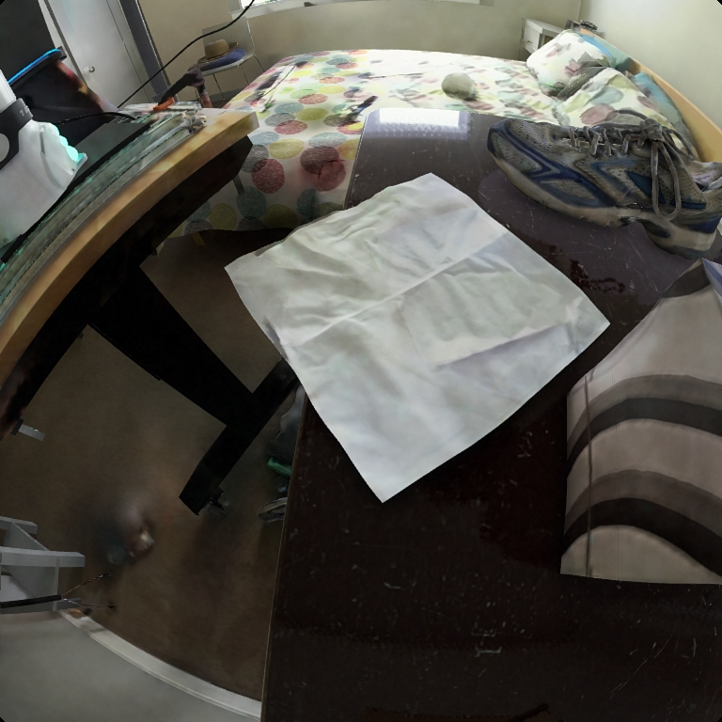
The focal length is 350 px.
**Question:** Which sits in front relative to the camera, the surface at (546, 586) or the grey blue sneaker at (548, 156)?
**Answer:** surface at (546, 586)

**Question:** From where the camera stands, is the white sheet at (423, 328) or the surface at (713, 478) closer?
**Answer:** surface at (713, 478)

**Question:** Is it the case that the surface at (419, 539) lies farther from the camera than the surface at (615, 549)?
**Answer:** Yes

**Question:** depth of the surface at (515, 319)
Measure in centimeters. Leave out the unit.
**Answer:** 22.1

**Question:** Depth of the surface at (280, 249) from the viewer in centimeters? Leave out the unit.
**Answer:** 26.3

**Question:** Along the viewing direction, how far away is the surface at (421, 601) in centimeters? Leave out the unit.
**Answer:** 15.3

**Question:** I'd like to know the distance between the grey blue sneaker at (548, 156) and the white sheet at (423, 328). Measure in centimeters. Leave out the unit.
**Answer:** 20.2

